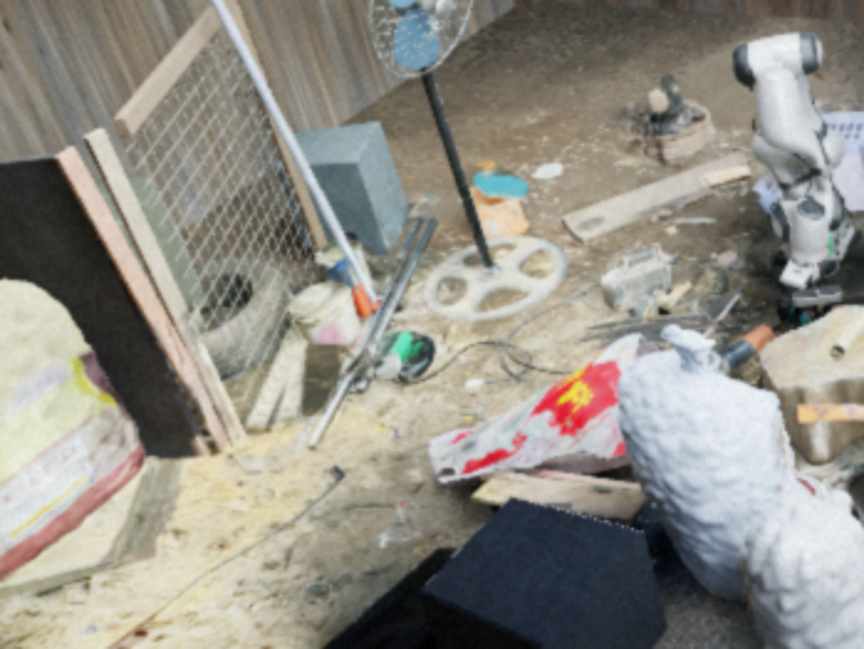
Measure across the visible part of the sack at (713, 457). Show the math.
Real size ~ 31.3 cm
Edge pixels: (656, 506), (779, 403)
Apparent size = sqrt((779 - 656)**2 + (506 - 403)**2) = 160 px
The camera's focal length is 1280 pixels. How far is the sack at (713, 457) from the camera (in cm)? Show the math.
Distance from the camera = focal length * real size / apparent size = 1280 * 31.3 / 160 = 250.4 cm
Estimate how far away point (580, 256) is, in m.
3.884
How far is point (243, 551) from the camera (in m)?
3.046
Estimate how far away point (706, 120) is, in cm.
429.3
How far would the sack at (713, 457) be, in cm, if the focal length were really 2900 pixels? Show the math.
Distance from the camera = focal length * real size / apparent size = 2900 * 31.3 / 160 = 567.3 cm
